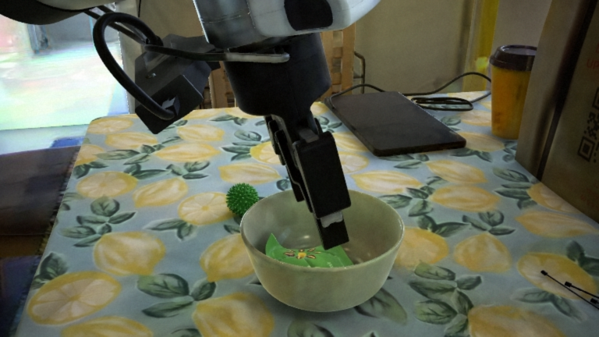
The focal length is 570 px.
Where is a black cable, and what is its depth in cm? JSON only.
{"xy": [462, 101], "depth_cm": 97.6}
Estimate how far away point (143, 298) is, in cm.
50.8
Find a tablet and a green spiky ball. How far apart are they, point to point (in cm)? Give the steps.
Tablet: at (385, 119), depth ≈ 90.8 cm
Green spiky ball: at (240, 200), depth ≈ 63.6 cm
Offset in the image plane ≈ 23.4 cm
Depth offset = 90.8 - 63.6 = 27.2 cm
Distance = √(offset in the image plane² + depth offset²) = √(23.4² + 27.2²) = 35.9 cm
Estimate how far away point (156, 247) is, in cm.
59.0
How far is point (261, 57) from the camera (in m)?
0.361
